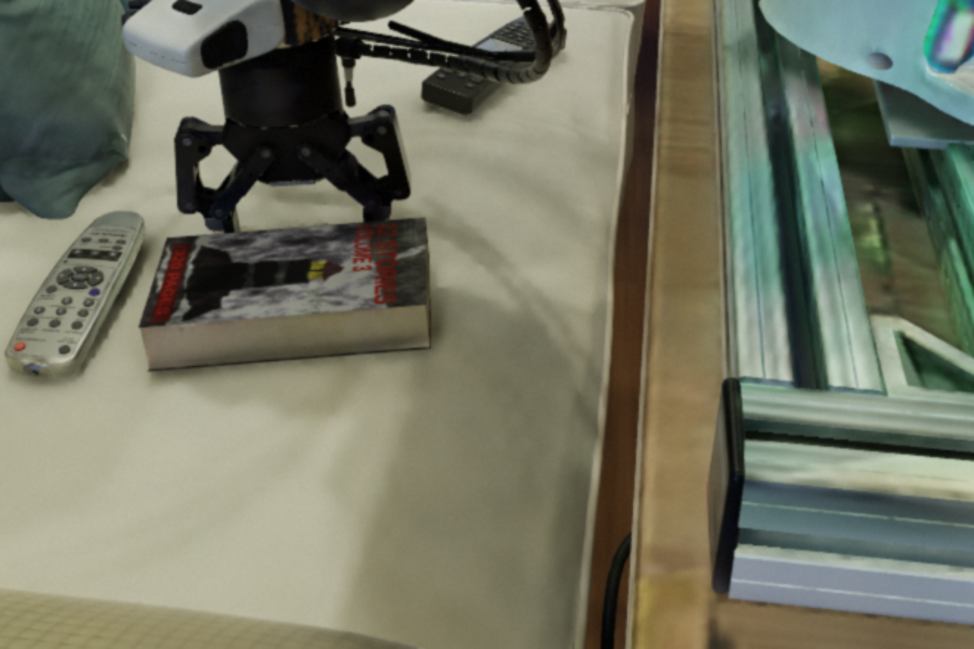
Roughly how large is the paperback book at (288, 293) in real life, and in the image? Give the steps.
Real span ≈ 17.4 cm
Opposite edges: (144, 305), (429, 282)
Apparent span = √((429 - 144)² + (305 - 282)²) = 286 px
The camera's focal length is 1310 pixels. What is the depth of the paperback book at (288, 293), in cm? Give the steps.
Distance from the camera = focal length × real span / apparent span = 1310 × 17.4 / 286 = 79.7 cm
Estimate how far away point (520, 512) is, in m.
0.70
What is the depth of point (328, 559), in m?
0.66
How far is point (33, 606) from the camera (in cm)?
42.6
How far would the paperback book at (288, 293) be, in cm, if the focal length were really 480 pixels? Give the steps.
Distance from the camera = focal length × real span / apparent span = 480 × 17.4 / 286 = 29.2 cm
